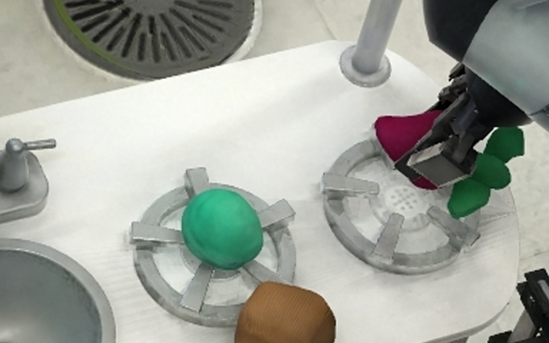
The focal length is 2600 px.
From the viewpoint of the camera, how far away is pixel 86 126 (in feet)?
7.056

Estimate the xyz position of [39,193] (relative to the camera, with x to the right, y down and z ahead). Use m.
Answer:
(-0.188, 0.018, 2.085)

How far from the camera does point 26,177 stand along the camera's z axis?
207.8 centimetres

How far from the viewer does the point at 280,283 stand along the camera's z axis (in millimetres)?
2022

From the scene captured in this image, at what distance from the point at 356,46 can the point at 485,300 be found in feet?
0.827

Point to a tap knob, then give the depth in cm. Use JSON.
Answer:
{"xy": [9, 167], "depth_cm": 205.9}

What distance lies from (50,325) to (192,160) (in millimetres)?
183

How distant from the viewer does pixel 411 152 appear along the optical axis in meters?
2.049

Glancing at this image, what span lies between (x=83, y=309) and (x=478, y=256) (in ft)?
1.090

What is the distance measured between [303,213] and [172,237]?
0.415 ft

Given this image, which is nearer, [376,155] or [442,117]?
[442,117]

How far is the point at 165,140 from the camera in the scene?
2.157 meters

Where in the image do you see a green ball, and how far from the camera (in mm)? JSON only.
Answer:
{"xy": [239, 233], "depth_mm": 2039}

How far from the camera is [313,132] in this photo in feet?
7.186

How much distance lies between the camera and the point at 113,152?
2141 millimetres

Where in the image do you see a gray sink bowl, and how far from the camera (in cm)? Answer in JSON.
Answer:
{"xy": [29, 299], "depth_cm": 209.3}

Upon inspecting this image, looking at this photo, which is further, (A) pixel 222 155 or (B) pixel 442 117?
(A) pixel 222 155

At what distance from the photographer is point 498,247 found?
215.8 cm

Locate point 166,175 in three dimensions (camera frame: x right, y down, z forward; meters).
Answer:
(-0.089, 0.003, 2.138)
